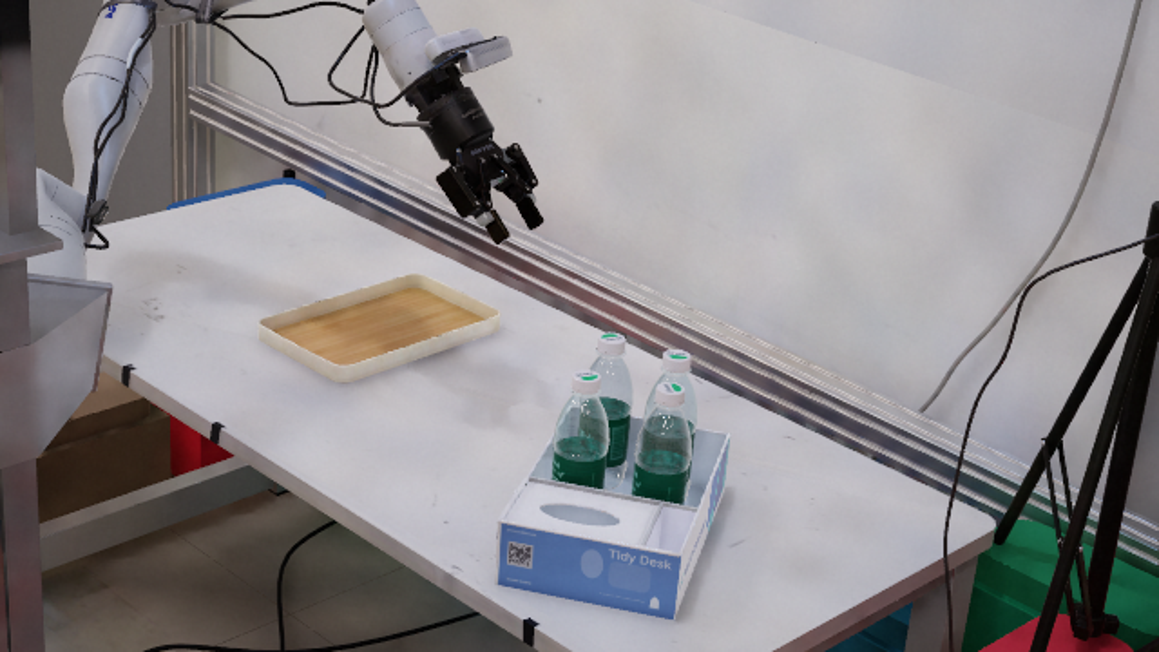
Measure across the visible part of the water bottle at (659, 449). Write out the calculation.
Actual span ≈ 6.3 cm
Endpoints: (635, 446), (691, 455)
Span in the image = √((691 - 635)² + (455 - 446)²) = 57 px
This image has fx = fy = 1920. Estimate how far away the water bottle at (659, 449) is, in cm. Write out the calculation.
Distance = focal length · actual span / span in the image = 1920 · 6.3 / 57 = 212.2 cm
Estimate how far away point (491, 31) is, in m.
3.040
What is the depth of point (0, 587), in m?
1.864
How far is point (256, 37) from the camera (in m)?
3.509
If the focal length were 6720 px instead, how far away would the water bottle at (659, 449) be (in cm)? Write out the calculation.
Distance = focal length · actual span / span in the image = 6720 · 6.3 / 57 = 742.7 cm
